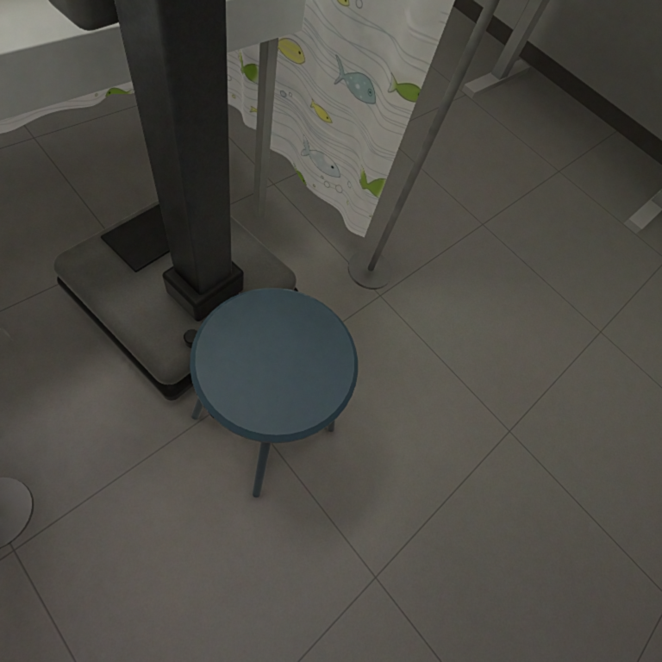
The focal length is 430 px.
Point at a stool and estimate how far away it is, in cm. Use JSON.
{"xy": [296, 361], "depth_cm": 82.5}
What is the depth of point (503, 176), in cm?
192.3
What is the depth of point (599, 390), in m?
1.49
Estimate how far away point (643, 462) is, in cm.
139.2
